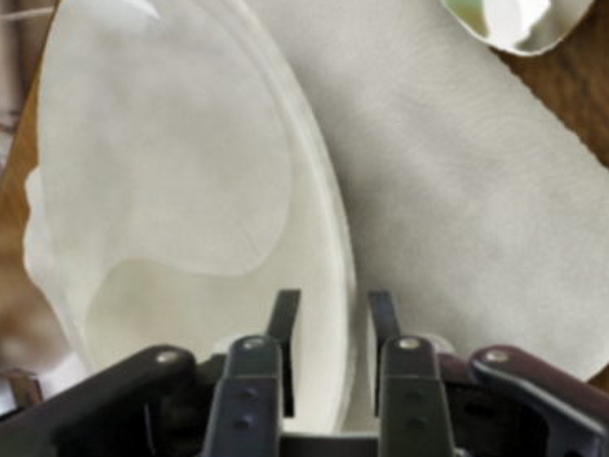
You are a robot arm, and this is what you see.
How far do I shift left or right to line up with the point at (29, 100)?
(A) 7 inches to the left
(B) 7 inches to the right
(A) 7 inches to the left
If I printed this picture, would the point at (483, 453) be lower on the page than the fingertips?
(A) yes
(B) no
(A) yes
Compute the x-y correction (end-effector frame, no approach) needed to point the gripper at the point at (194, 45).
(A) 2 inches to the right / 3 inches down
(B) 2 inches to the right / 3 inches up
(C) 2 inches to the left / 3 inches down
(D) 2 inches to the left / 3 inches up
(D) 2 inches to the left / 3 inches up
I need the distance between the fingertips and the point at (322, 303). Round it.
1 inch
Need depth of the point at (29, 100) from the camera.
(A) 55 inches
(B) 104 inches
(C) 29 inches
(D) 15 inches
(D) 15 inches
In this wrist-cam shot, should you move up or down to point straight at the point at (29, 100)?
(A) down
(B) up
(B) up
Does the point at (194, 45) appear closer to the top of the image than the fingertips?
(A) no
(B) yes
(B) yes
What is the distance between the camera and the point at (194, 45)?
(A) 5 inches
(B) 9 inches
(B) 9 inches
